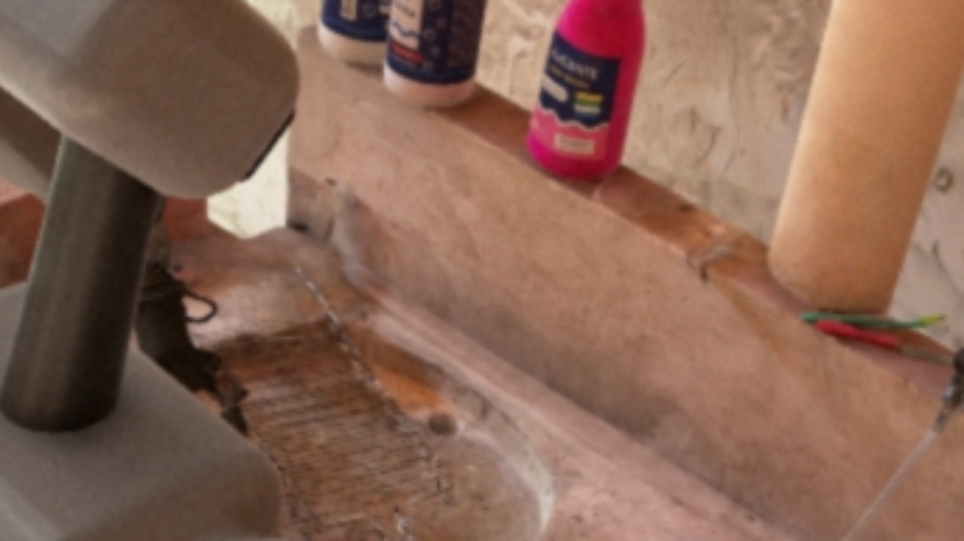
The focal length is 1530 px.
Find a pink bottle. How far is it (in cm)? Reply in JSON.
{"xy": [570, 133], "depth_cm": 163.5}
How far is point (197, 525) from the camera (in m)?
0.969
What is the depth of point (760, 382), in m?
1.604
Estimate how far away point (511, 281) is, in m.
1.770
